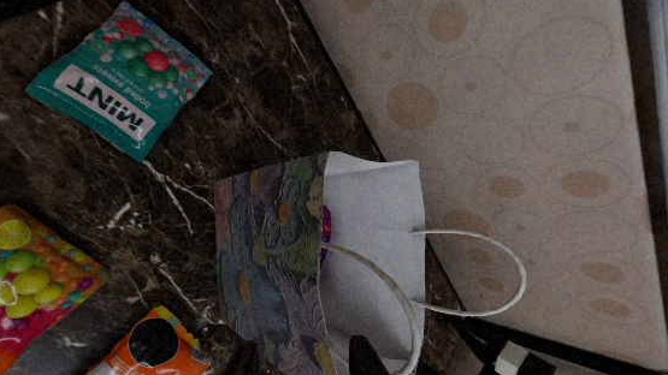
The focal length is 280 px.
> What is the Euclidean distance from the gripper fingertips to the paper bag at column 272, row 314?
It measures 19.4 cm.
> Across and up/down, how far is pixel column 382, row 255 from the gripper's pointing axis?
It's 9.1 cm right and 9.9 cm down.
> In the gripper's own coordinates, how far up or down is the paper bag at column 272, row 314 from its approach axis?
Move the gripper 13.1 cm down.
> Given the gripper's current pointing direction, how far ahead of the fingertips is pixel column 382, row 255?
Roughly 19.1 cm ahead of the tips.
